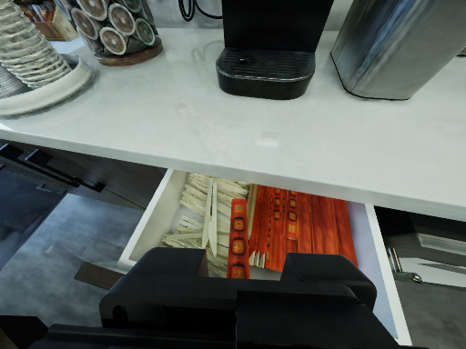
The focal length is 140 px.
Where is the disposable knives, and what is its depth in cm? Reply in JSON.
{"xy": [224, 252], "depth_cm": 27.2}
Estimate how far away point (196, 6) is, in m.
0.492
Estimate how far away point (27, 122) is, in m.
0.284
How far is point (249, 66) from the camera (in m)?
0.284
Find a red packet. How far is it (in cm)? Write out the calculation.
Location: (240, 228)
Opposite edges: (229, 238), (248, 238)
Apparent size = 248 - 229 = 19 px
Actual size ≈ 2.3 cm
Distance = focal length * actual size / apparent size = 140 * 2.3 / 19 = 16.9 cm
